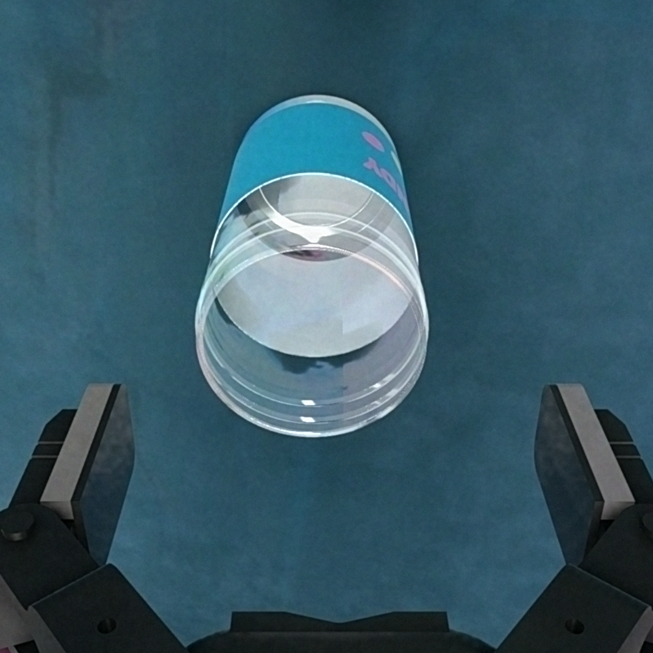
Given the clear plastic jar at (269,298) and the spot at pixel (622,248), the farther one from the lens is the spot at pixel (622,248).
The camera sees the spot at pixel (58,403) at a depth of 339 mm.
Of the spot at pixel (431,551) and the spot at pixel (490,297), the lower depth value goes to the spot at pixel (490,297).
